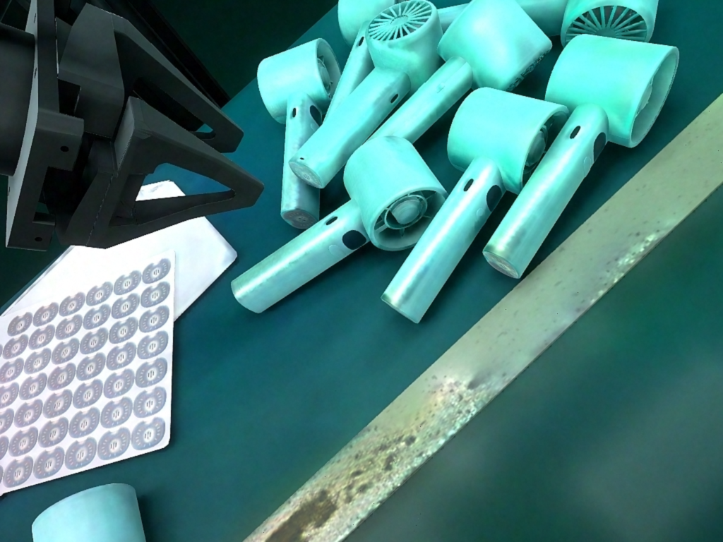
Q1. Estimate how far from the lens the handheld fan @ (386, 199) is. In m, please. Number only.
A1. 0.27

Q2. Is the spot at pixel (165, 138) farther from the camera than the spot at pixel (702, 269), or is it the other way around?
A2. spot at pixel (702, 269)

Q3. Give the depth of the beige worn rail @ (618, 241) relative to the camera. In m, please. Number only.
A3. 0.27

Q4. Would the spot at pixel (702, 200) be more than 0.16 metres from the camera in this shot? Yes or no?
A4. Yes

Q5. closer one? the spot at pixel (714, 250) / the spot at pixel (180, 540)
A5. spot at pixel (714, 250)

